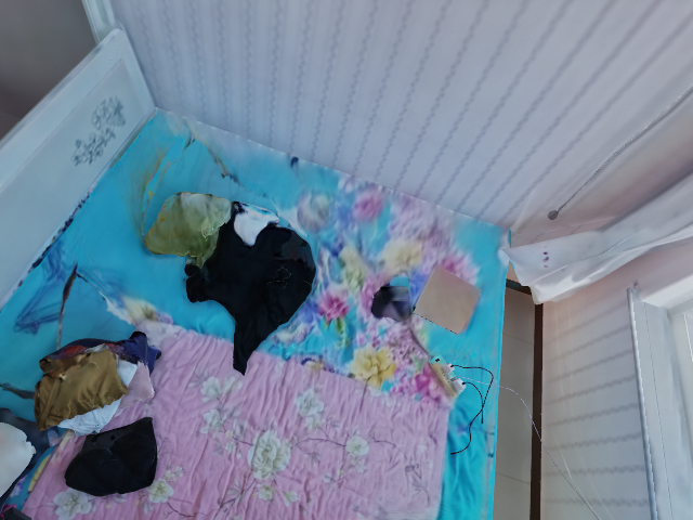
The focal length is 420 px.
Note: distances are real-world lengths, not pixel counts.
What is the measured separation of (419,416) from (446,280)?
0.673 metres

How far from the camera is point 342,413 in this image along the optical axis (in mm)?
1678

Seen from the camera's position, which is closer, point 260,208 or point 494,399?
point 494,399

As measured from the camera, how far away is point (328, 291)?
1.922 meters

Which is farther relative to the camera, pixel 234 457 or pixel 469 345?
pixel 469 345

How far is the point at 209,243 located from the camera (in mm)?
1879

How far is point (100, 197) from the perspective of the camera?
6.234ft

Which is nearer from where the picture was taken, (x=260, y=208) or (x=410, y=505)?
(x=410, y=505)

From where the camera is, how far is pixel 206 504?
4.727 ft

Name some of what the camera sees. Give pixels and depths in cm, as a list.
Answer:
- olive green garment [199, 225]: 185.3 cm
- black gadget [386, 301]: 194.9 cm
- olive-brown garment [97, 373]: 137.5 cm
- brown cardboard sheet [453, 311]: 199.8 cm
- small white garment [259, 218]: 199.6 cm
- black garment [95, 475]: 137.5 cm

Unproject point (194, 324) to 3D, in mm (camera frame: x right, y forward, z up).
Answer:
(-629, 1732, -266)

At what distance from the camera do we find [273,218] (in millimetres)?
2021

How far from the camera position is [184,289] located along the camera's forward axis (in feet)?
5.895

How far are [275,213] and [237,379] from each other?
2.671 feet

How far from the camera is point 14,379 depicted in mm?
1502

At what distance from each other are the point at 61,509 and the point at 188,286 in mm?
853

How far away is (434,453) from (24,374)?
1.572 metres

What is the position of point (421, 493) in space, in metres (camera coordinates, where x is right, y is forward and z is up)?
(0.288, 1.603, -0.893)
